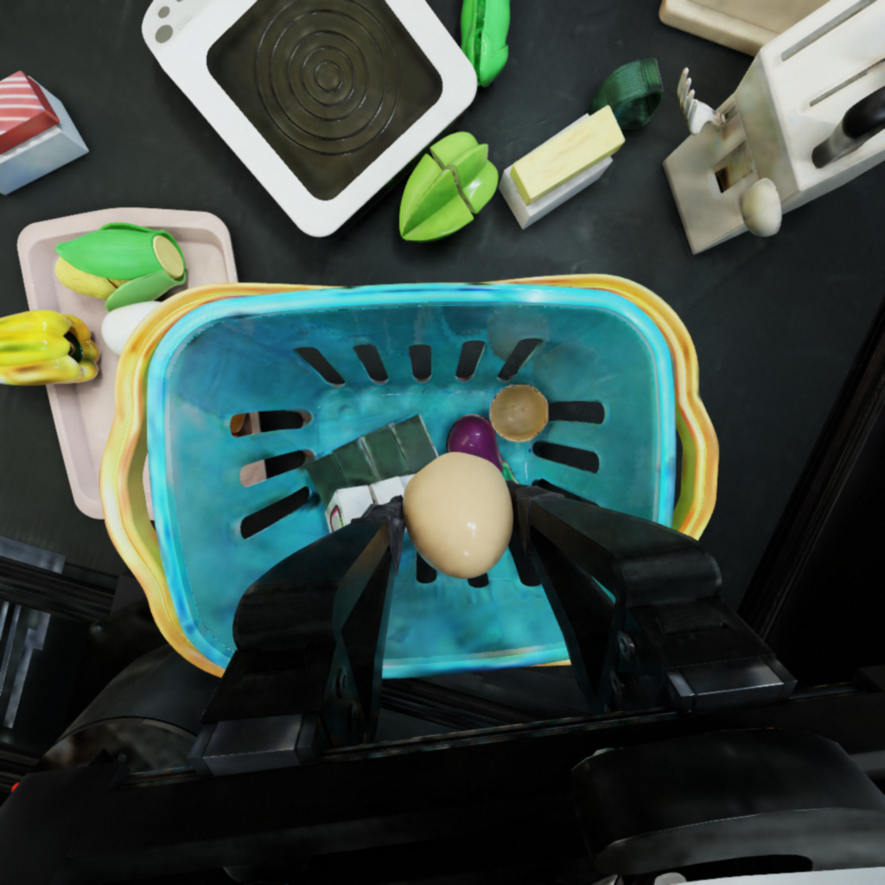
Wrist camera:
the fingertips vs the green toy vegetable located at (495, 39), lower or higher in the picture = lower
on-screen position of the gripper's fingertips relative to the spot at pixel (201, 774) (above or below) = above
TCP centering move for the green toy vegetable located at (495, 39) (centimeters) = right 4, up 22
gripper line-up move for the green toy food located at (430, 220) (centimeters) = left 0, up 11
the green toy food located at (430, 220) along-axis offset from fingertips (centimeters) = 17
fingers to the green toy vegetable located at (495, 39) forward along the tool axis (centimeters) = 21
